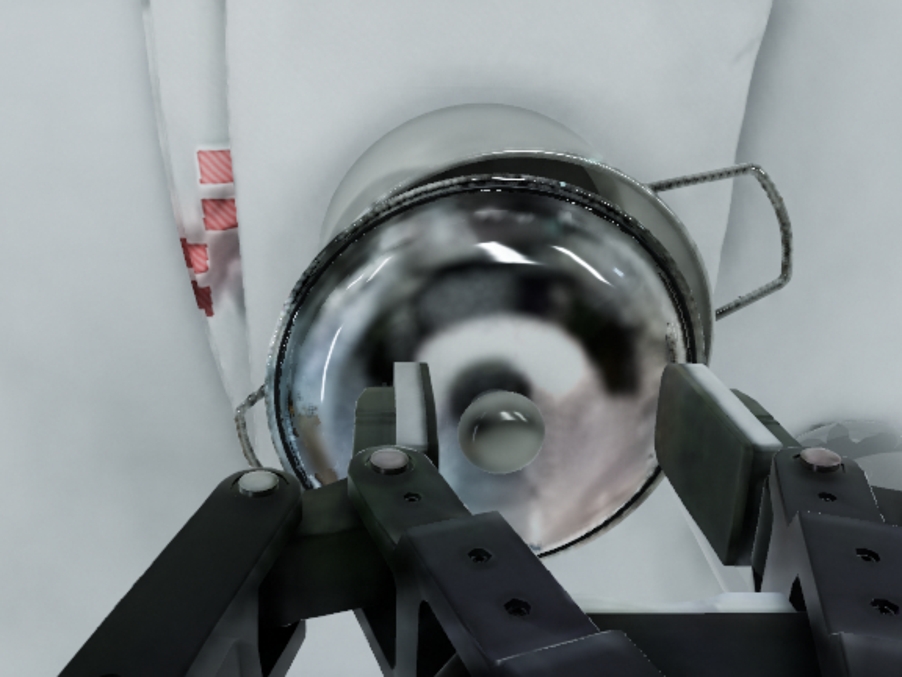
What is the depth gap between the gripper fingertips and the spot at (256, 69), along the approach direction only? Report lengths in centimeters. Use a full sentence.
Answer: The approach-axis offset between the TCP and the spot at (256, 69) is 7.5 centimeters.
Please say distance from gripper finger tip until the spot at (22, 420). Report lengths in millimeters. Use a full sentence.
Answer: Distance from the claw tips to the spot at (22, 420) is estimated at 186 millimeters.
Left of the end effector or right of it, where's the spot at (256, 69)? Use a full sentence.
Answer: Horizontally, the spot at (256, 69) is offset from the gripper to the left.
